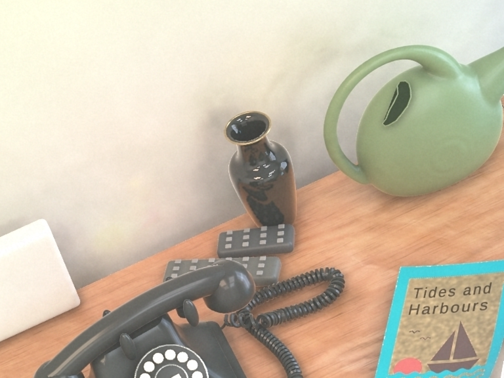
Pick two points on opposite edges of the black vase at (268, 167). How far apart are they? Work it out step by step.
Physical size ~ 7.2 cm
Endpoints: (229, 172), (292, 165)
Apparent size = sqrt((292 - 229)**2 + (172 - 165)**2) = 63 px
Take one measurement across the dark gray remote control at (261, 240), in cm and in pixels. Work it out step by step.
Physical size ~ 8.9 cm
Endpoints: (217, 246), (294, 237)
Apparent size = sqrt((294 - 217)**2 + (246 - 237)**2) = 78 px
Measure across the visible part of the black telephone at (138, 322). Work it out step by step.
Physical size ~ 24.0 cm
Endpoints: (39, 366), (251, 274)
Apparent size = sqrt((251 - 39)**2 + (366 - 274)**2) = 231 px
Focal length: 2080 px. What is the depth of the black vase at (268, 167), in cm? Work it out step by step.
Depth = focal length * physical size / apparent size = 2080 * 7.2 / 63 = 237.7 cm
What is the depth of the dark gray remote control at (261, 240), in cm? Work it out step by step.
Depth = focal length * physical size / apparent size = 2080 * 8.9 / 78 = 237.3 cm
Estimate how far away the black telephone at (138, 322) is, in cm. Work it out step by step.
Depth = focal length * physical size / apparent size = 2080 * 24.0 / 231 = 216.1 cm
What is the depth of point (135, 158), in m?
2.376
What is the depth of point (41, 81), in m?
2.268
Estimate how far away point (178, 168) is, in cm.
240.7
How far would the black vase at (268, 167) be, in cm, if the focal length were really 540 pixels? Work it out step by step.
Depth = focal length * physical size / apparent size = 540 * 7.2 / 63 = 61.7 cm
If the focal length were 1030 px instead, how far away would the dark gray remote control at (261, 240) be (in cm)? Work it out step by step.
Depth = focal length * physical size / apparent size = 1030 * 8.9 / 78 = 117.5 cm
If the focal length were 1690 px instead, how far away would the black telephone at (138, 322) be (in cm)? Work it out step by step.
Depth = focal length * physical size / apparent size = 1690 * 24.0 / 231 = 175.6 cm
